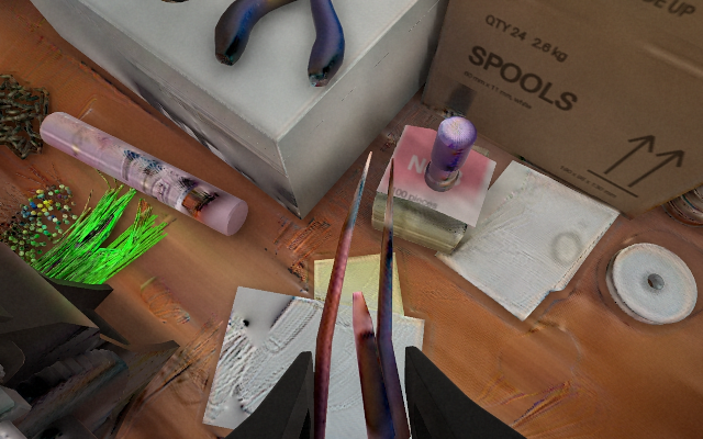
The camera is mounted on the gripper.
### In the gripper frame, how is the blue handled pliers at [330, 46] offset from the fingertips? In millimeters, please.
left 10mm, up 86mm, forward 138mm

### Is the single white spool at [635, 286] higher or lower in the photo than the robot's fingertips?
higher

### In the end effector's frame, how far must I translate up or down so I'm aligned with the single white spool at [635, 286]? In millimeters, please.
down 67mm

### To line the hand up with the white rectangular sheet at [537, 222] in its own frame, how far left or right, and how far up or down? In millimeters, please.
right 145mm, down 35mm

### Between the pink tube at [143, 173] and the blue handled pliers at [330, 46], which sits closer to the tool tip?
the blue handled pliers

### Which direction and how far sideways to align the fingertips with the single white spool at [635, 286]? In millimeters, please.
right 200mm

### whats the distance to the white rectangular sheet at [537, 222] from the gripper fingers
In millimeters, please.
239mm

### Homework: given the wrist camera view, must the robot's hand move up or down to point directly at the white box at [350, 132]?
up

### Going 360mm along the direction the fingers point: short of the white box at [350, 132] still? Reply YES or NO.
NO

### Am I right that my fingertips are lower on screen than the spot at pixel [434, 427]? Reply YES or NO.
NO

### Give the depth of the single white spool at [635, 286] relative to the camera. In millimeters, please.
276mm

